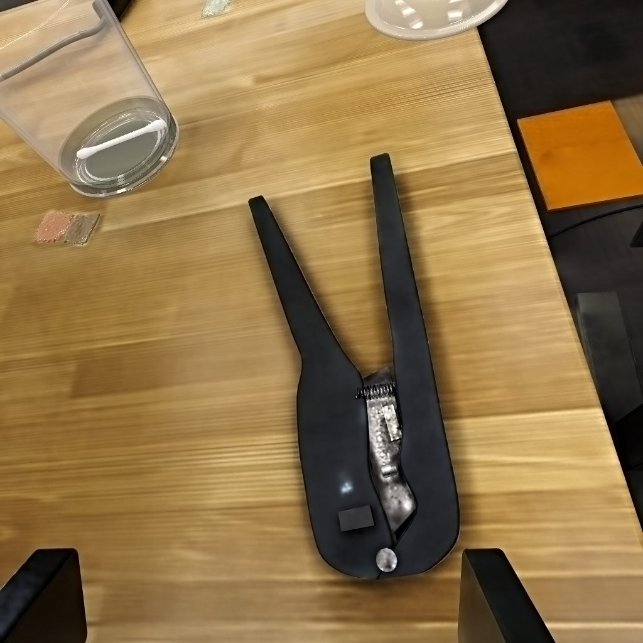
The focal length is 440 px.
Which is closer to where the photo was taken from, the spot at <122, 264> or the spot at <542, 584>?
spot at <542, 584>

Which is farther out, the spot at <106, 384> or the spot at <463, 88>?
spot at <463, 88>

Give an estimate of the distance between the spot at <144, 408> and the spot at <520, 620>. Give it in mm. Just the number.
181

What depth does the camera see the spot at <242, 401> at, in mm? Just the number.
198

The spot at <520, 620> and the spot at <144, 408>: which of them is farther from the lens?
spot at <144, 408>

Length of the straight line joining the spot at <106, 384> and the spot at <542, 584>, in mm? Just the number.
202

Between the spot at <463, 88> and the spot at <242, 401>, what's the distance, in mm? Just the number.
215

